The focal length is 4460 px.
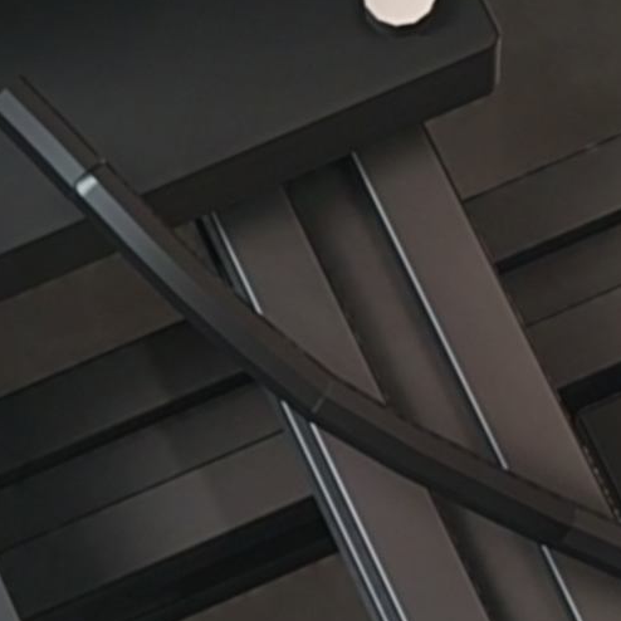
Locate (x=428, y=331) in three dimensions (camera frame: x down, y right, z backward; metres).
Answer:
(0.003, 0.015, -0.564)

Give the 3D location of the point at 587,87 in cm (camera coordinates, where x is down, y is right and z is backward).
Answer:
(-6.9, 8.5, -137.9)

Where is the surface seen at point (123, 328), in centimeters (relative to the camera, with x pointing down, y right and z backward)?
(0.6, -5.7, -135.6)

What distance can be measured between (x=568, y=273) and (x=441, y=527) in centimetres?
6.0

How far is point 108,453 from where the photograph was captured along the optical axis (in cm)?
59.1

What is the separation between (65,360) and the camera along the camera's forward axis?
4.440ft

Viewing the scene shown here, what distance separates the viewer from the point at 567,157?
23.56 inches

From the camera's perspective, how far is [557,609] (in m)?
0.551

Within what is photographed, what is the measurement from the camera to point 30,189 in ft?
1.802

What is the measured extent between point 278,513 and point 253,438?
0.013 metres

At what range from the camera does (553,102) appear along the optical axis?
1377 millimetres

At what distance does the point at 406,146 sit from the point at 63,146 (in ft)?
0.210

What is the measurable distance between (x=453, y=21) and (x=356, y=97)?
0.051 ft

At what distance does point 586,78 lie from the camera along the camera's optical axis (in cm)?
138.0

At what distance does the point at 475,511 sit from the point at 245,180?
56 millimetres

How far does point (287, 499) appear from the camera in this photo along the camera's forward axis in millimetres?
583

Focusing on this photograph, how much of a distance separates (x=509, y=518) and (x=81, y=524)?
0.075 m

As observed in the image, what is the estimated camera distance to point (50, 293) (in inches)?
53.56
